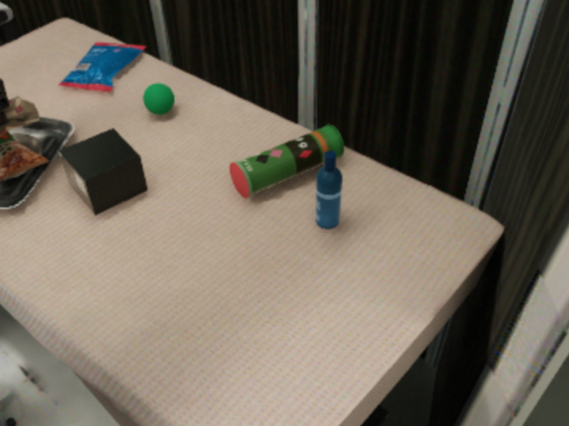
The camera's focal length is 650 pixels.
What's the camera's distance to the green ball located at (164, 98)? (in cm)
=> 132 cm, roughly.
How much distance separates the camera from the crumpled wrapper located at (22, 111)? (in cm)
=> Maybe 119 cm.
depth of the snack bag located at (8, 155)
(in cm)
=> It's about 120 cm away.
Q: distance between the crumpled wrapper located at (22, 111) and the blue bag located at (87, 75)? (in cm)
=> Estimated: 27 cm.
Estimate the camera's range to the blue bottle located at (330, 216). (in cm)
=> I'd say 109 cm.
